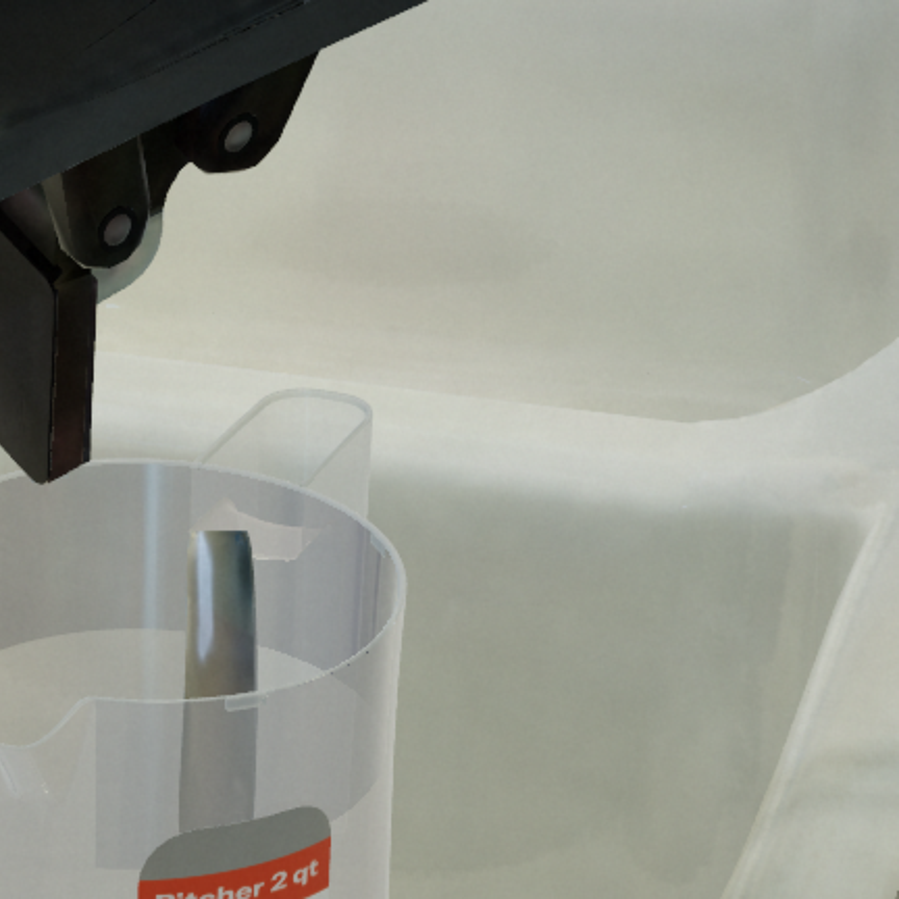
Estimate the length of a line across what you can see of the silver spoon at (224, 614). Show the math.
Real span ~ 1.8 cm
Endpoints: (185, 614), (255, 614)
Span in the image = 255 - 185 = 70 px
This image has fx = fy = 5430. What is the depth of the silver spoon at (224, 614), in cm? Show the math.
Distance = focal length * real span / span in the image = 5430 * 1.8 / 70 = 139.6 cm
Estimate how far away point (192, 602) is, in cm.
134.0
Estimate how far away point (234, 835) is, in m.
1.240
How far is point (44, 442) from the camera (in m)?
0.681
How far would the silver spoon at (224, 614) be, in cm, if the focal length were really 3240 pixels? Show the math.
Distance = focal length * real span / span in the image = 3240 * 1.8 / 70 = 83.3 cm
